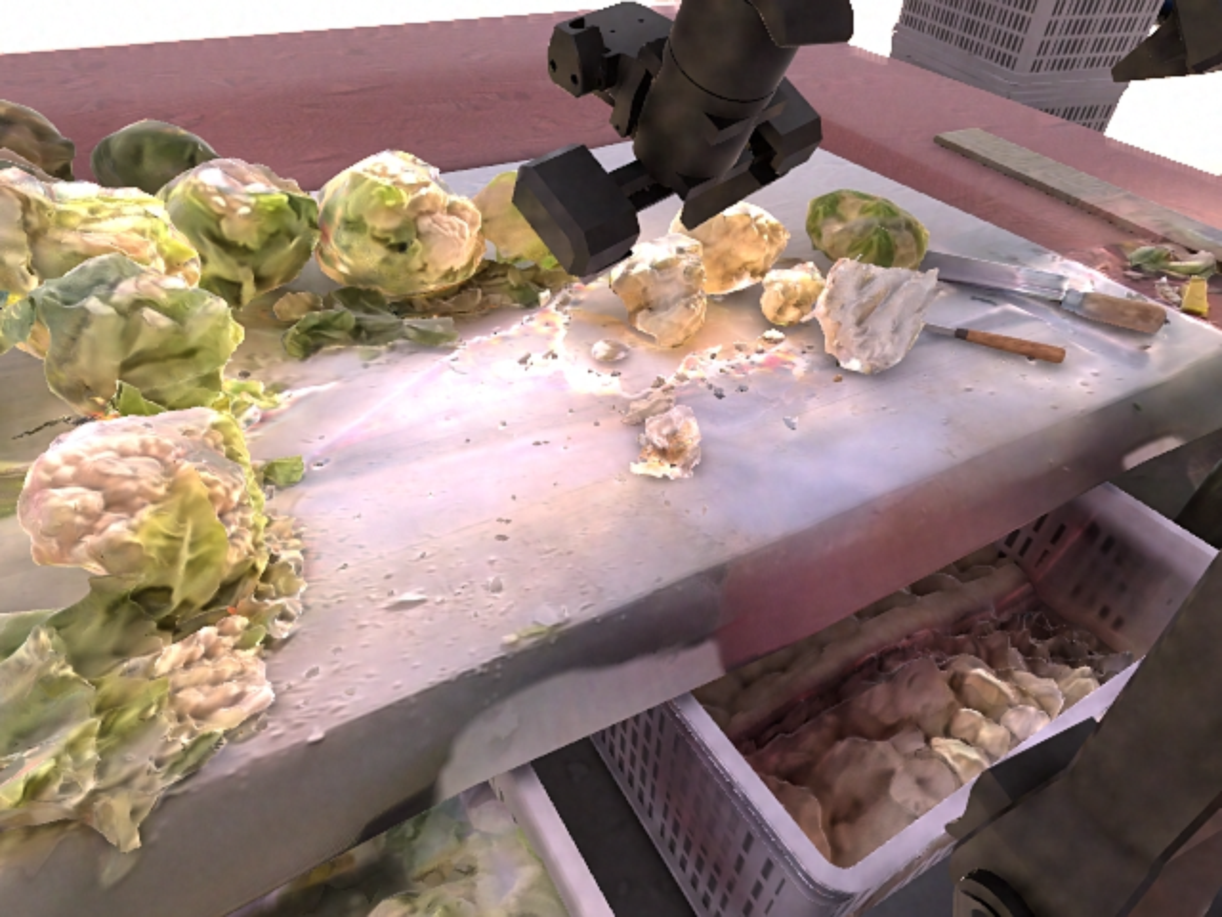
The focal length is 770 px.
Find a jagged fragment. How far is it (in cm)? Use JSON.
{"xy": [674, 428], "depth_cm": 65.4}
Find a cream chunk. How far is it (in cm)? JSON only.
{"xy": [806, 281], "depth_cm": 84.0}
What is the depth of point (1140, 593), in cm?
76.6
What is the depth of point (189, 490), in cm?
47.9
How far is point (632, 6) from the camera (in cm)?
42.1
